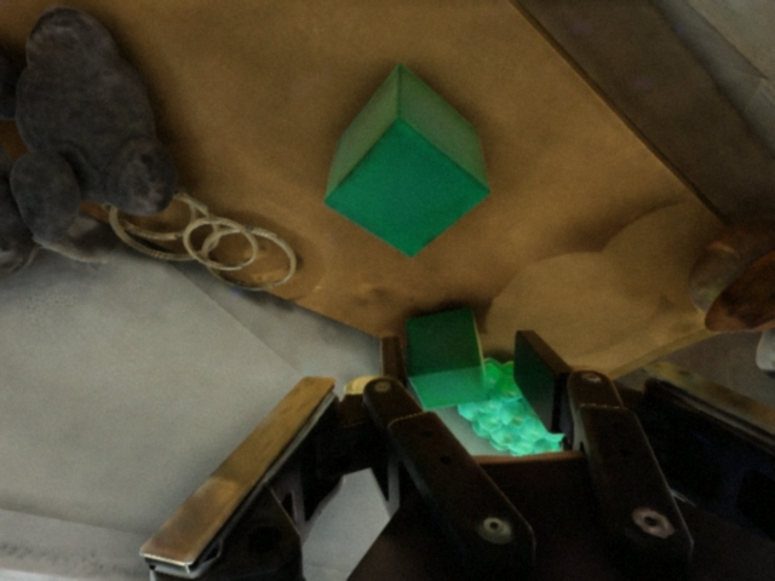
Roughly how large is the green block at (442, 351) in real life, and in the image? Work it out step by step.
Actual size ≈ 4.0 cm
Opposite edges: (436, 313), (452, 405)
Size in the image = √((452 - 436)² + (405 - 313)²) = 93 px
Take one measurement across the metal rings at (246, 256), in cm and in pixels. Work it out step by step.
Actual size ≈ 4.0 cm
Opposite edges: (182, 239), (295, 270)
Size in the image = √((295 - 182)² + (270 - 239)²) = 117 px
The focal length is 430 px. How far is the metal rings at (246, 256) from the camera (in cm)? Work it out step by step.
Distance from the camera = focal length × actual size / size in the image = 430 × 4.0 / 117 = 14.7 cm
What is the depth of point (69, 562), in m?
0.09
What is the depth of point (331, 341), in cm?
18.3
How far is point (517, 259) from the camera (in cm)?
16.4
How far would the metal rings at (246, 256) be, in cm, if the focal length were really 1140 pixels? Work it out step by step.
Distance from the camera = focal length × actual size / size in the image = 1140 × 4.0 / 117 = 39.0 cm
